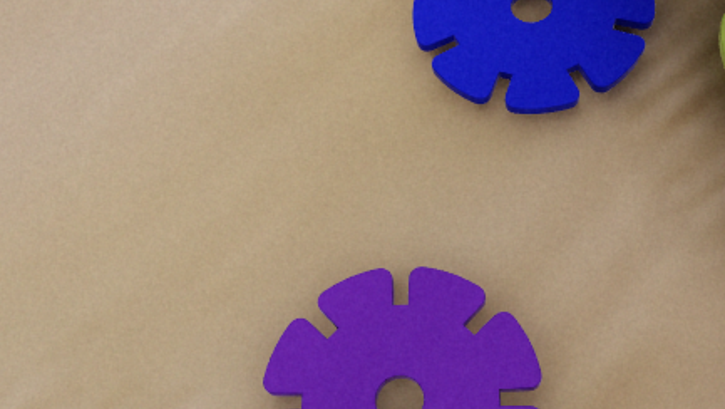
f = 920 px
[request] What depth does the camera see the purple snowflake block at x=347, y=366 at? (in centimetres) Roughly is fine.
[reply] 11
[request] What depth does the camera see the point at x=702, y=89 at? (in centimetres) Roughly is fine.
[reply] 12
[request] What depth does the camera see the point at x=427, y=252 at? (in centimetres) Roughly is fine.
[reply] 12
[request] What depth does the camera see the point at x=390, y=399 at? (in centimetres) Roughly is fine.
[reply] 11
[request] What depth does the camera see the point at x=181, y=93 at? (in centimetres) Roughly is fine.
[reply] 13
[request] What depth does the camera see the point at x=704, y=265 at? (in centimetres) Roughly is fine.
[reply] 11
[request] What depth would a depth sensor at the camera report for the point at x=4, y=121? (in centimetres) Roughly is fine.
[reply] 14
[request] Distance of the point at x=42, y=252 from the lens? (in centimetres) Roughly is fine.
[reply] 12
